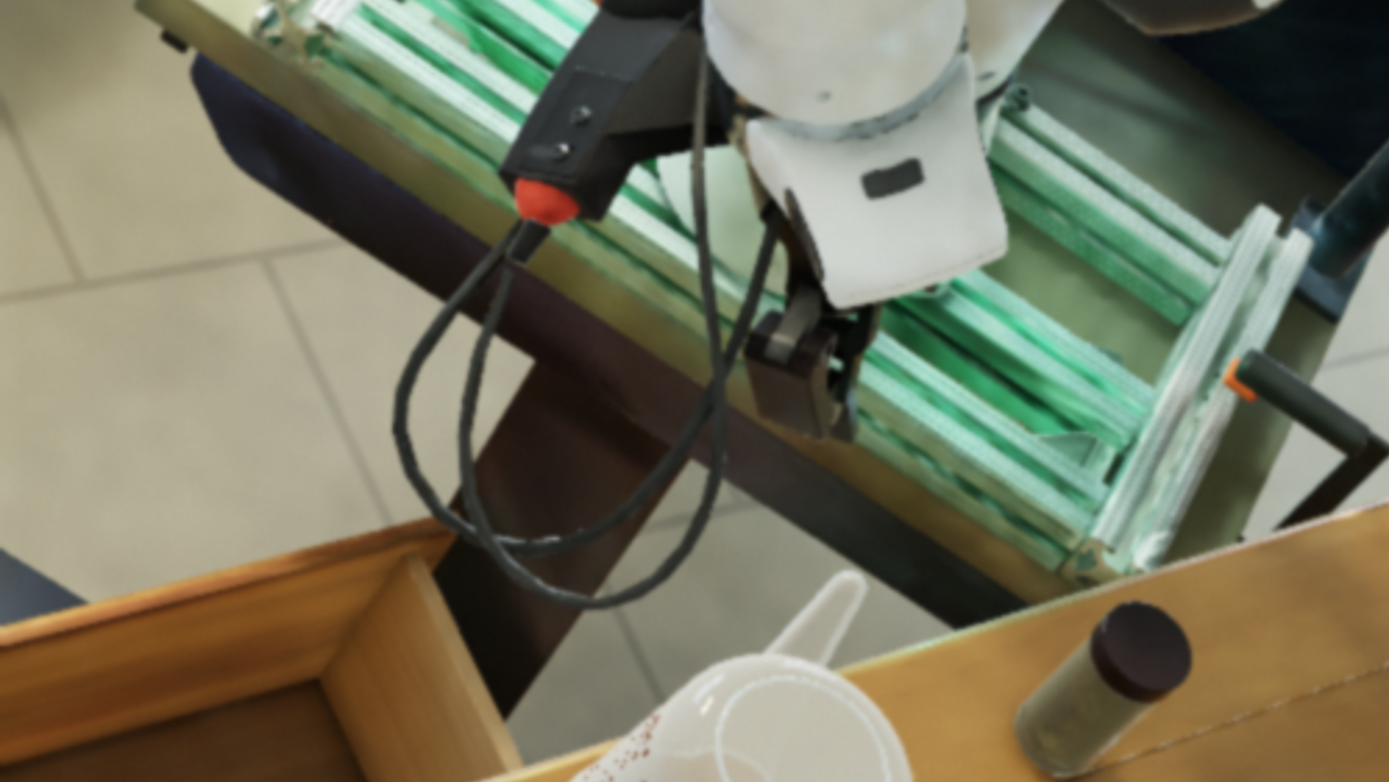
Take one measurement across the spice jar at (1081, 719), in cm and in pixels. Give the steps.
True span ≈ 4.1 cm
Edges: (1043, 681), (1110, 748)
Span in the image = √((1110 − 1043)² + (748 − 681)²) = 95 px
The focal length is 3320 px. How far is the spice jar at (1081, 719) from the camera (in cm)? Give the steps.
Depth = focal length × true span / span in the image = 3320 × 4.1 / 95 = 143.3 cm
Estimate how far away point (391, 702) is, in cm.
182.5
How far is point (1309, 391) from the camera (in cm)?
171.3
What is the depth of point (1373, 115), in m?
1.838
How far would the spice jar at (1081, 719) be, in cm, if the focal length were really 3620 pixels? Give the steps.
Depth = focal length × true span / span in the image = 3620 × 4.1 / 95 = 156.2 cm
